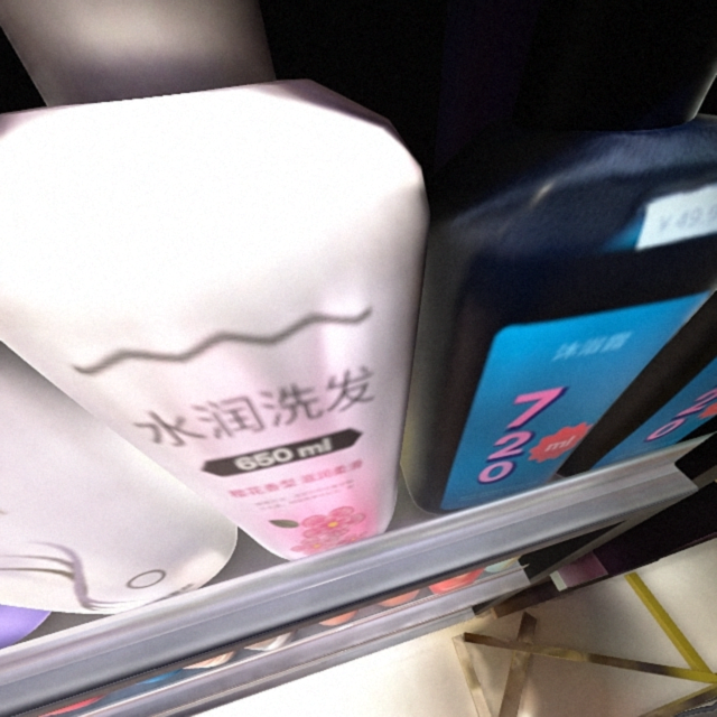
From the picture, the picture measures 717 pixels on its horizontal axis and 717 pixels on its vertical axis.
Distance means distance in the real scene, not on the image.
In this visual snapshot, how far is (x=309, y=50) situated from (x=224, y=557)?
1.483 feet

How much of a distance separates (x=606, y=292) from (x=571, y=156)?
0.030 metres

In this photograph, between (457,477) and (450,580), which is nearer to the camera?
(457,477)

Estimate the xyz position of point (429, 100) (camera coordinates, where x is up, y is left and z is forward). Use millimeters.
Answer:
(315, -87, 365)

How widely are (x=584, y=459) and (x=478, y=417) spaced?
105mm

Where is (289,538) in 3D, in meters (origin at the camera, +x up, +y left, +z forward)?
(-0.072, 0.028, 0.121)

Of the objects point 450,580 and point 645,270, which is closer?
point 645,270

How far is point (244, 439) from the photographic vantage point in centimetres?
6.9

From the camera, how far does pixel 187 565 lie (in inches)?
5.18

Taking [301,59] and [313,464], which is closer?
[313,464]

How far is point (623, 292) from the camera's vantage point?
0.068 meters

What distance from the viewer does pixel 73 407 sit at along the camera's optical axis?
0.244 ft

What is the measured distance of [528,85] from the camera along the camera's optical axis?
0.210 feet

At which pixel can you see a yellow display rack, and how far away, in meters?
(653, 605), 0.695 meters

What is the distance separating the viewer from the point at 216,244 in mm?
41

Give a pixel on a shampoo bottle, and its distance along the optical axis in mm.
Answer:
[225, 305], 46 mm

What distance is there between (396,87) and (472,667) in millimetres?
1047

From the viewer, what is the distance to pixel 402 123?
1.229 feet

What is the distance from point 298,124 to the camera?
0.128 ft
